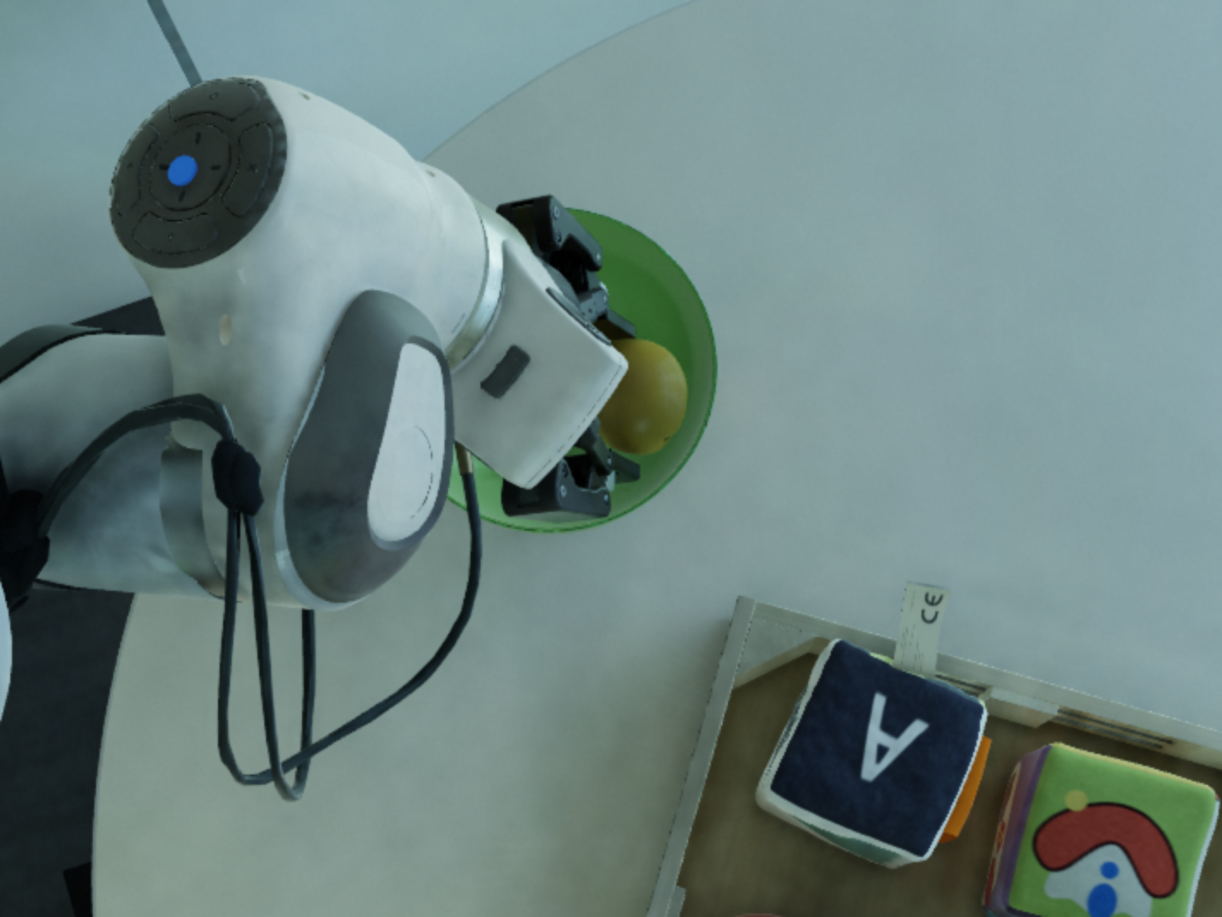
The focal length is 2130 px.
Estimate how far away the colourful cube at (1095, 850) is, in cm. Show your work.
Actual size ~ 9.2 cm
Edge pixels: (999, 825), (1199, 877)
Size in the image = sqrt((1199 - 999)**2 + (877 - 825)**2) = 207 px
Depth = focal length * actual size / size in the image = 2130 * 9.2 / 207 = 94.7 cm
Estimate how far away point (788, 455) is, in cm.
104.7
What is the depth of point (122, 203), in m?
0.713
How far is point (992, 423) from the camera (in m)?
1.046
